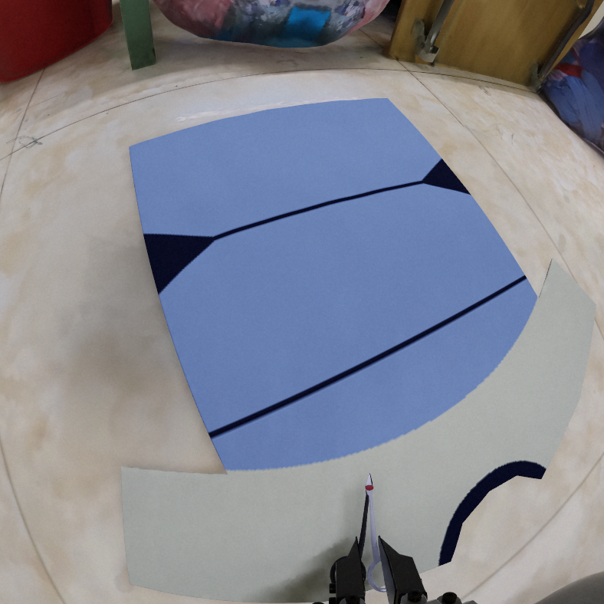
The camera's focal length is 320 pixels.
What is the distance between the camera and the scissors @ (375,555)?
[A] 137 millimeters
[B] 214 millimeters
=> [A]
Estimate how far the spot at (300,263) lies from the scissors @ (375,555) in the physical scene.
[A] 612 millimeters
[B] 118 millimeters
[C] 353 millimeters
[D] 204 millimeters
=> [D]
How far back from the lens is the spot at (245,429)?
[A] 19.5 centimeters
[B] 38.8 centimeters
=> [A]
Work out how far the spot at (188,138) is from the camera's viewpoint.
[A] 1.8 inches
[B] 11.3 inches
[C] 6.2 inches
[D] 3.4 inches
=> [B]
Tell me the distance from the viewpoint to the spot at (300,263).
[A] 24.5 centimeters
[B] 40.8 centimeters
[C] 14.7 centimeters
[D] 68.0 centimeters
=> [A]
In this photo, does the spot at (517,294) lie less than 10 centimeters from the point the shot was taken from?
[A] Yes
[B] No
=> [B]
